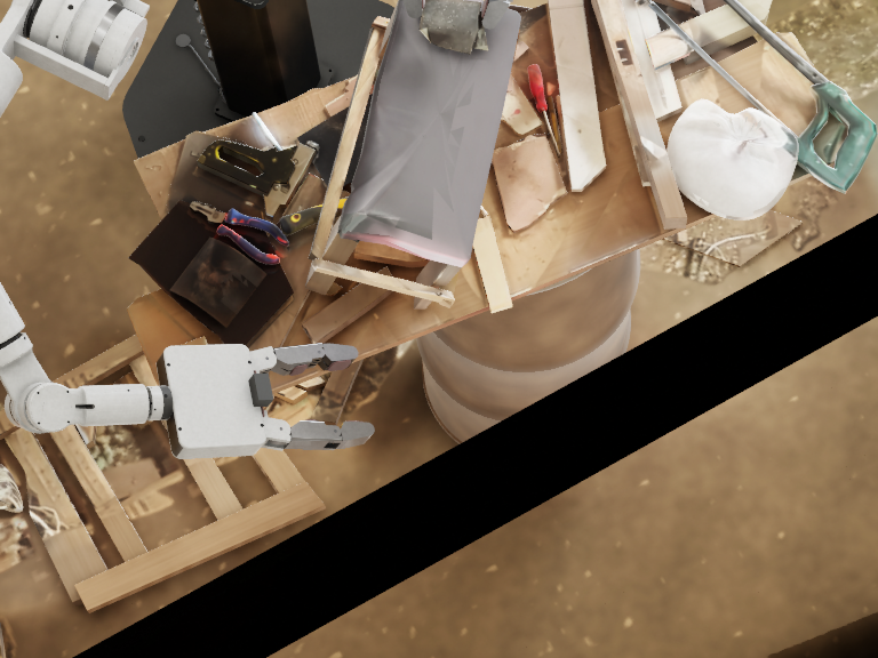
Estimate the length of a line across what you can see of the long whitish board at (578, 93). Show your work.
True size: about 5.5 cm
Edge pixels: (560, 96), (595, 92)
Size in pixels = sqrt((595 - 560)^2 + (96 - 92)^2) = 35 px
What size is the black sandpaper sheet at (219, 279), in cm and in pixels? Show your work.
True size: about 10.4 cm
Edge pixels: (199, 307), (240, 252)
Size in pixels = sqrt((240 - 199)^2 + (307 - 252)^2) = 69 px
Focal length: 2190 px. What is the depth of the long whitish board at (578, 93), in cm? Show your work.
Distance from the camera = focal length * true size / size in pixels = 2190 * 5.5 / 35 = 344.1 cm
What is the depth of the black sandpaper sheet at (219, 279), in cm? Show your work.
Distance from the camera = focal length * true size / size in pixels = 2190 * 10.4 / 69 = 330.1 cm
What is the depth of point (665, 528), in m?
4.154
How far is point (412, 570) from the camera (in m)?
1.382
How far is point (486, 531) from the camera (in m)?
1.395
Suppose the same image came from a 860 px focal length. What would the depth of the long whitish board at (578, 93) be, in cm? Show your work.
Distance from the camera = focal length * true size / size in pixels = 860 * 5.5 / 35 = 135.1 cm
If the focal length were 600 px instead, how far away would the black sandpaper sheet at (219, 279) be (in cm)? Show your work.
Distance from the camera = focal length * true size / size in pixels = 600 * 10.4 / 69 = 90.4 cm
